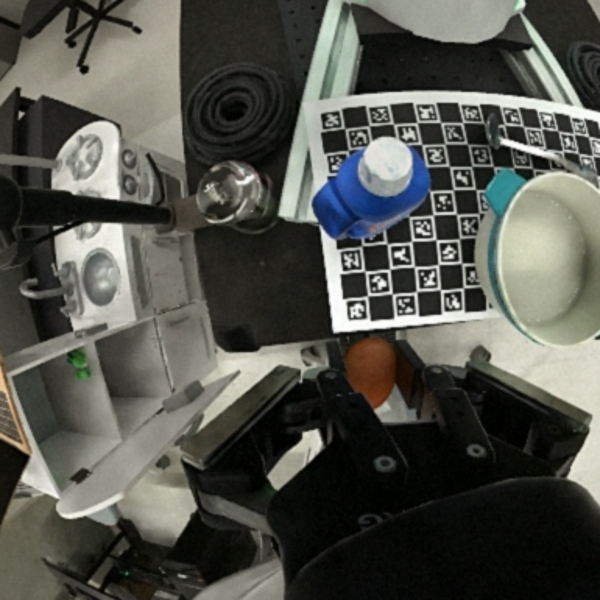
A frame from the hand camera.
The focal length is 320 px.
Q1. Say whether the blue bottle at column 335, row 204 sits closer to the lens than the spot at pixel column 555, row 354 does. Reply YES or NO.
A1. YES.

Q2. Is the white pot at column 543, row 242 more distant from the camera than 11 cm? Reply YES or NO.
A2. YES.

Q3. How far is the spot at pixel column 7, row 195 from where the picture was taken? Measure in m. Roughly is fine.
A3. 0.12 m.

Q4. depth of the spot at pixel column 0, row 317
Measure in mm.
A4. 745 mm.

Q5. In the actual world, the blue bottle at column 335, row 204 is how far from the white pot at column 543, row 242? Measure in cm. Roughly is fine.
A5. 19 cm.

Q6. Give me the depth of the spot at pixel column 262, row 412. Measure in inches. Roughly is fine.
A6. 4 in.

